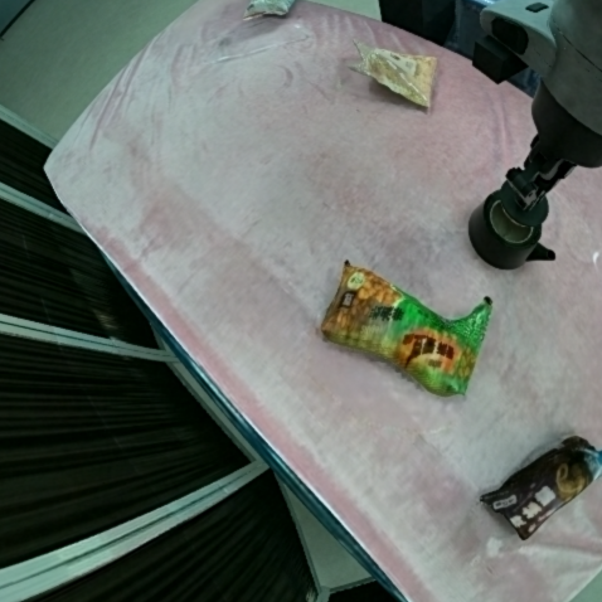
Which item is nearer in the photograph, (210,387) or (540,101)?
(540,101)

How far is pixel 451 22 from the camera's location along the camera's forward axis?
0.686 metres

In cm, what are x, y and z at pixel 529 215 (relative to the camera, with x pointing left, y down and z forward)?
(-24.9, -9.7, 32.8)

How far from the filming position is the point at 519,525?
32.5 centimetres

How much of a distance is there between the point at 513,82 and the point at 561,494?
793 millimetres

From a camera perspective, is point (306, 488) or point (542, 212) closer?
point (542, 212)

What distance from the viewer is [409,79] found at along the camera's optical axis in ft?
1.531

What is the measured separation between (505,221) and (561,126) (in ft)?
0.872

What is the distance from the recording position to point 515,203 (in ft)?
1.097

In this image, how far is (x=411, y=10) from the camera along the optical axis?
636mm

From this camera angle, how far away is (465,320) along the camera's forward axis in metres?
0.387

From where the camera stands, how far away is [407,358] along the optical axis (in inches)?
15.79

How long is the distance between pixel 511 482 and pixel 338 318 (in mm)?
309

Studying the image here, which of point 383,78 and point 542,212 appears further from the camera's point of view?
point 383,78

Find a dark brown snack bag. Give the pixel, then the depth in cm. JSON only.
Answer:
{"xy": [520, 490], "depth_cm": 34.0}

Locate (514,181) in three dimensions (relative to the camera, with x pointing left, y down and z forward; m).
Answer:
(-0.174, -0.099, 0.245)

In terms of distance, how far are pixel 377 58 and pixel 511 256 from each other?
1.128ft

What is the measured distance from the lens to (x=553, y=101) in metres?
0.176
